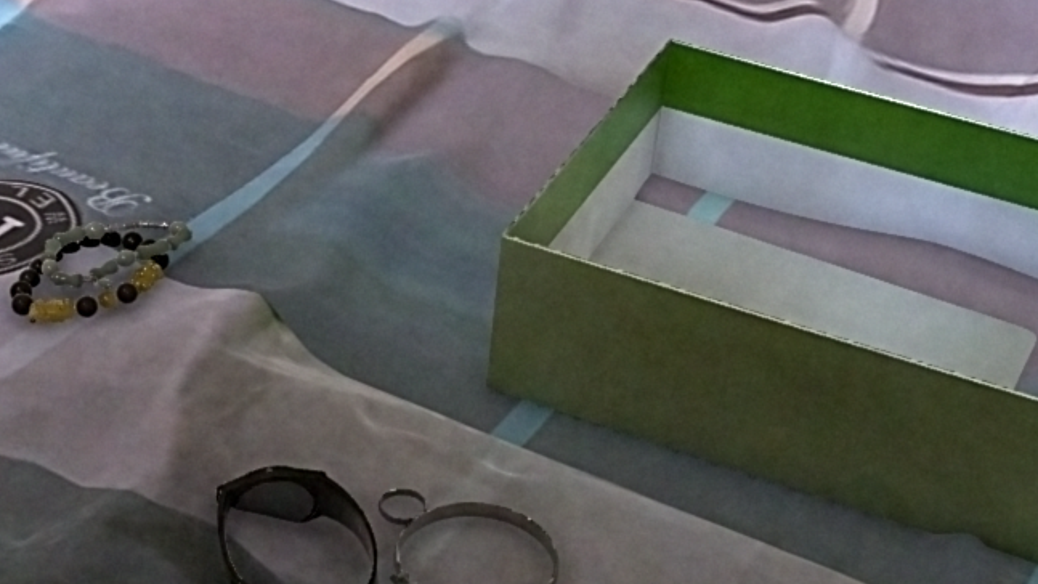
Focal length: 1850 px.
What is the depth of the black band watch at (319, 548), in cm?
63.3
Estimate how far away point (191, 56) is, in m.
0.967
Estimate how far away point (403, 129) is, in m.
0.913
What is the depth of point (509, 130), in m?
0.920
